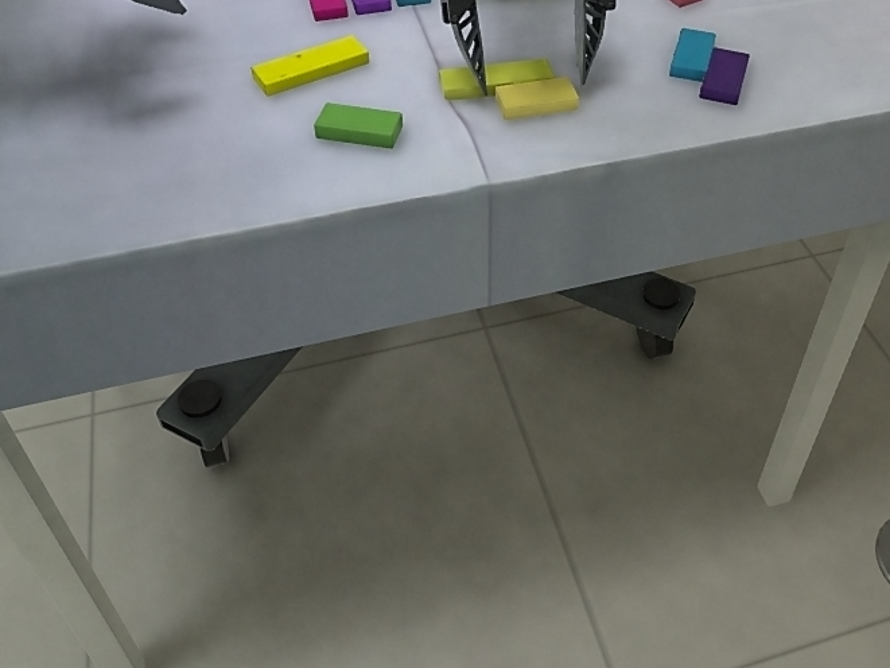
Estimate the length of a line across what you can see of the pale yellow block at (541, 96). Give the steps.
Actual span: about 6.2 cm
Opposite edges: (498, 103), (576, 92)
Apparent span = sqrt((576 - 498)^2 + (103 - 92)^2) = 79 px
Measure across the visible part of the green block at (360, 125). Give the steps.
Actual span: about 6.3 cm
Opposite edges: (316, 119), (401, 131)
Apparent span = sqrt((401 - 316)^2 + (131 - 119)^2) = 86 px
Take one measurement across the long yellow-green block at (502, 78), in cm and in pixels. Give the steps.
Actual span: about 9.2 cm
Opposite edges: (440, 85), (553, 73)
Apparent span = sqrt((553 - 440)^2 + (85 - 73)^2) = 114 px
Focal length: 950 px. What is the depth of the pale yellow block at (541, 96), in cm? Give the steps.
Depth = focal length * actual span / apparent span = 950 * 6.2 / 79 = 74.6 cm
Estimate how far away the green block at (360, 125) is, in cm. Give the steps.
Depth = focal length * actual span / apparent span = 950 * 6.3 / 86 = 69.6 cm
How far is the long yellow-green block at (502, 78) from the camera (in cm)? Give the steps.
Depth = focal length * actual span / apparent span = 950 * 9.2 / 114 = 76.7 cm
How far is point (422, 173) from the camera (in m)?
0.693
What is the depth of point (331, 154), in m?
0.706
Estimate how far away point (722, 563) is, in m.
1.259
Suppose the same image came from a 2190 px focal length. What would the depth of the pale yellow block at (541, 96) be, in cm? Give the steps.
Depth = focal length * actual span / apparent span = 2190 * 6.2 / 79 = 171.9 cm
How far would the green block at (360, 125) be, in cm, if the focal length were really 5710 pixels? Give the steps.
Depth = focal length * actual span / apparent span = 5710 * 6.3 / 86 = 418.3 cm
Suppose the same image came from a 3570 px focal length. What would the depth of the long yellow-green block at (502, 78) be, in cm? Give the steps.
Depth = focal length * actual span / apparent span = 3570 * 9.2 / 114 = 288.1 cm
